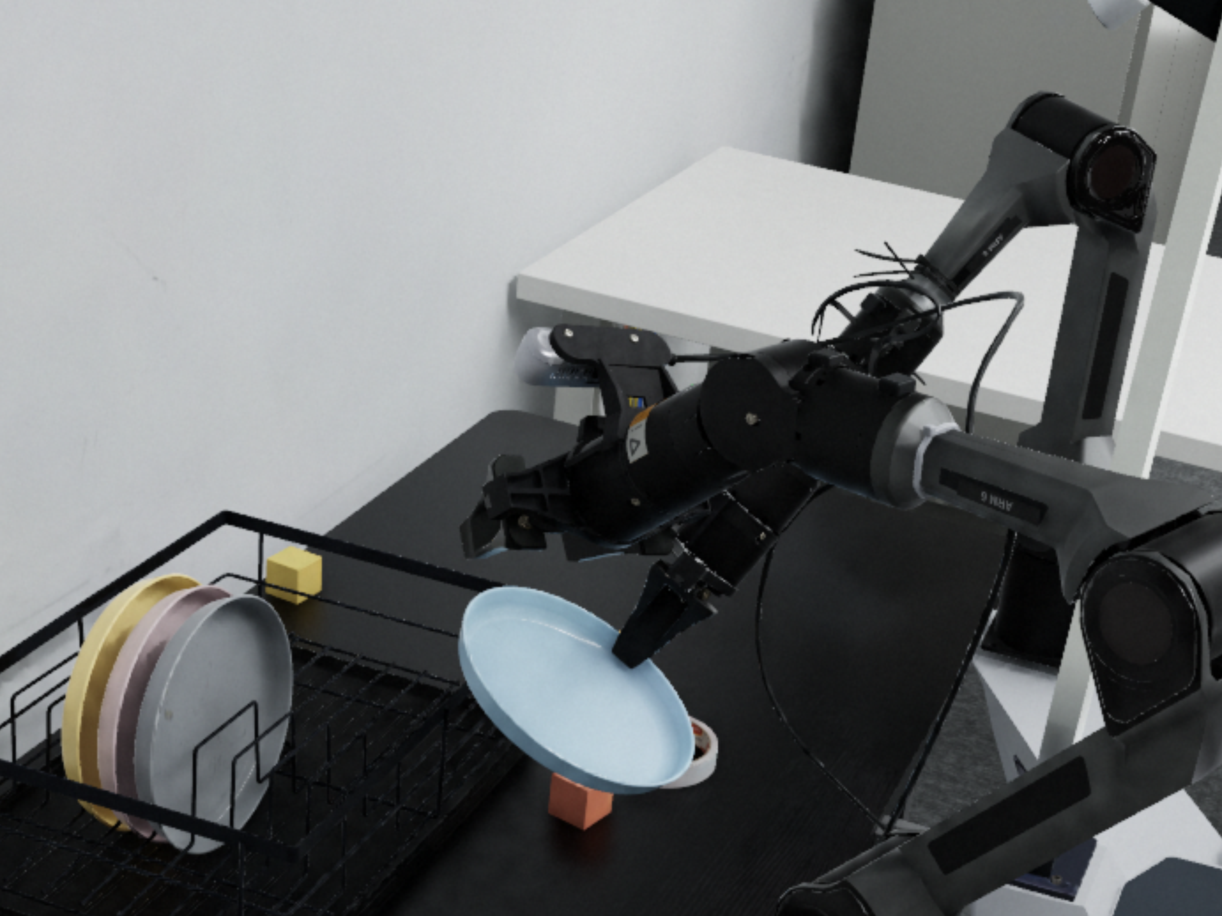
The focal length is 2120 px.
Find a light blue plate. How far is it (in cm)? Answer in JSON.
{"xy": [632, 724], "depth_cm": 146.6}
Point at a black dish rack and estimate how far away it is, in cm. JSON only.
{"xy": [391, 777], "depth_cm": 160.8}
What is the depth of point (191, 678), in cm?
144.8
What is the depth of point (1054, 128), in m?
1.475
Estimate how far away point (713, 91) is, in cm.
307.1
